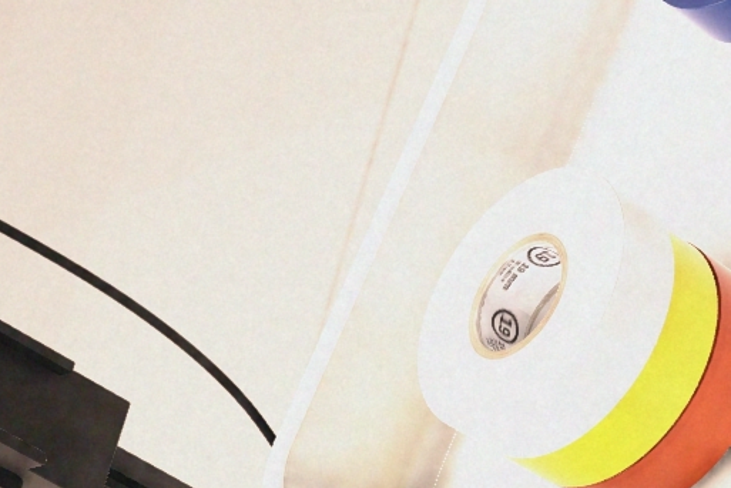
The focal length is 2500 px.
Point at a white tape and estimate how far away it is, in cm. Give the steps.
Pixel: (517, 393)
Edge pixels: (466, 435), (627, 192)
Apparent span = sqrt((627 - 466)^2 + (435 - 192)^2) = 291 px
True span: about 7.5 cm
Depth = focal length * true span / apparent span = 2500 * 7.5 / 291 = 64.4 cm
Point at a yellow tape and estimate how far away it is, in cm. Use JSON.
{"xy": [678, 380], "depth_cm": 63.8}
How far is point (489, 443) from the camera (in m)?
0.651
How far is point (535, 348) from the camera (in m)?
0.638
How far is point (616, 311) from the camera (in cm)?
62.4
